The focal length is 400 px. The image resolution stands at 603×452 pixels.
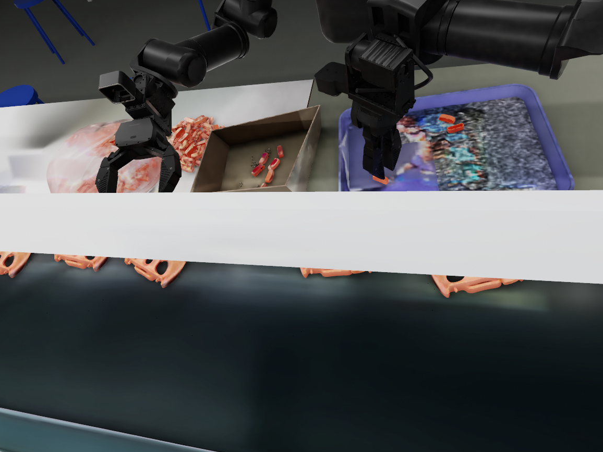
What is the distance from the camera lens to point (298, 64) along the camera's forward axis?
94.51 inches

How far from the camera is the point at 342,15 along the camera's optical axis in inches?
30.36

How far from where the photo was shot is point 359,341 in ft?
2.123

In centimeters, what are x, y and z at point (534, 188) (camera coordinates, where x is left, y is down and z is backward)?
(-42.1, -6.8, -72.7)

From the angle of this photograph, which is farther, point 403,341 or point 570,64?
point 570,64

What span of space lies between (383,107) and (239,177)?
419 mm

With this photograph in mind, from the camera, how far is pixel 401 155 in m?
0.848

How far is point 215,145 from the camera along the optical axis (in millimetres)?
929

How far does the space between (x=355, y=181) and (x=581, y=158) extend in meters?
0.419

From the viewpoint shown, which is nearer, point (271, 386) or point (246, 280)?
point (271, 386)

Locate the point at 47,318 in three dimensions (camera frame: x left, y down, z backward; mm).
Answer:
(524, 190, -808)

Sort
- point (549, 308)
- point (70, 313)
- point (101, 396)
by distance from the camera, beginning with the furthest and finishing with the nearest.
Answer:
point (70, 313)
point (101, 396)
point (549, 308)

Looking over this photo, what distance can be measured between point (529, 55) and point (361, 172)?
15.69 inches

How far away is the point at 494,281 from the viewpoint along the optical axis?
64.0 centimetres

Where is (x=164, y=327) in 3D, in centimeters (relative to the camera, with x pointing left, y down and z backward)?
(25.6, 19.0, -73.8)

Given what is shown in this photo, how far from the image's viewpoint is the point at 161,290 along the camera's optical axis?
0.786 meters

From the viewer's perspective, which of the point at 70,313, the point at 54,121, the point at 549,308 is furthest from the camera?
the point at 54,121

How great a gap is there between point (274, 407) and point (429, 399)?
23.2 cm

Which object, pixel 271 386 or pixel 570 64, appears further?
pixel 570 64

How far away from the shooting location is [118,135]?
0.753 metres

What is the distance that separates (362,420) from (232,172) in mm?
592

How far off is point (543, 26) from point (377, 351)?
1.603ft

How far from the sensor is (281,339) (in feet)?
2.220
